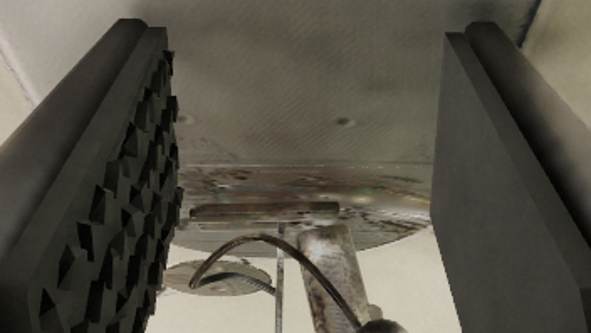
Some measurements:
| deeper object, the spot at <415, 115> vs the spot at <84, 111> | the spot at <415, 115> |
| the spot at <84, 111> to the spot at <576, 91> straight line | 6.7 cm |
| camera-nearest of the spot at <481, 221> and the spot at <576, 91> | the spot at <481, 221> |
